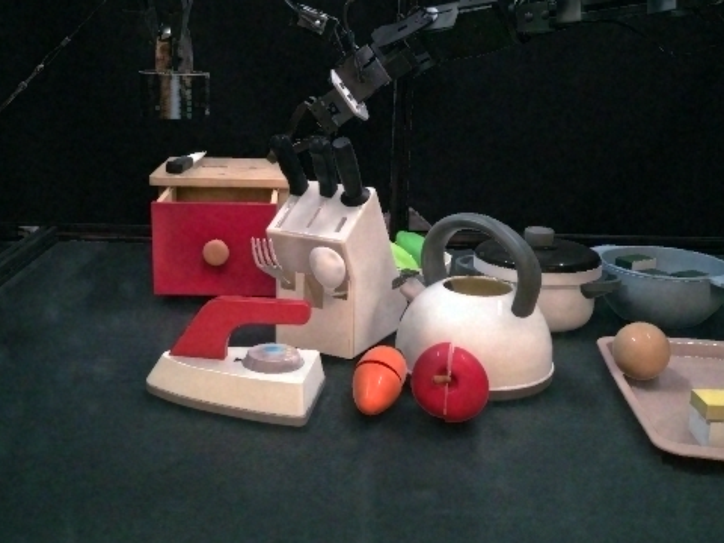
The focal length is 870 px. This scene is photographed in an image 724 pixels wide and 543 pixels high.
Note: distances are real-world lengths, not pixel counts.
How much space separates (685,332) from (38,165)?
0.758 metres

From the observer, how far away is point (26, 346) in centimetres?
70.3

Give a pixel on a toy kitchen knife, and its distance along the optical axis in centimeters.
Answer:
(317, 151), 64.5 centimeters

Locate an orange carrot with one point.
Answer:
[376, 368]

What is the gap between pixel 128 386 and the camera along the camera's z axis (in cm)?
63.1

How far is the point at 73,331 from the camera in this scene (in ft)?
2.438

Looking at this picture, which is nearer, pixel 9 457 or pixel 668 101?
pixel 9 457

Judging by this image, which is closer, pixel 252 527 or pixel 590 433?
pixel 252 527

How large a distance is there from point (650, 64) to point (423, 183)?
0.999ft

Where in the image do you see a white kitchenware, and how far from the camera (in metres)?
(447, 306), 0.640 metres

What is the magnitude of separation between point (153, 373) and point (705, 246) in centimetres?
75.9

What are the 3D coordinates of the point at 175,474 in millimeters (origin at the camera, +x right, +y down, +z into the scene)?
(-109, 119, 509)

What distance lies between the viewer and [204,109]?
0.694 m

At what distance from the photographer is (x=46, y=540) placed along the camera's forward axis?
43.7 centimetres

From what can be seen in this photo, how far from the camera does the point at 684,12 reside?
31.54 inches

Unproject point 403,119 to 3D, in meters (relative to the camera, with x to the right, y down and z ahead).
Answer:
(0.049, -0.181, 1.043)

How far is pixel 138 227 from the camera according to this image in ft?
3.484

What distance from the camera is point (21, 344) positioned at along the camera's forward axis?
0.706 m

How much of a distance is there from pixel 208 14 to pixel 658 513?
76.7cm

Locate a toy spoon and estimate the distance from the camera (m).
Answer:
[323,264], 0.647 m

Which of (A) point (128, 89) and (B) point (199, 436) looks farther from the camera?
(A) point (128, 89)
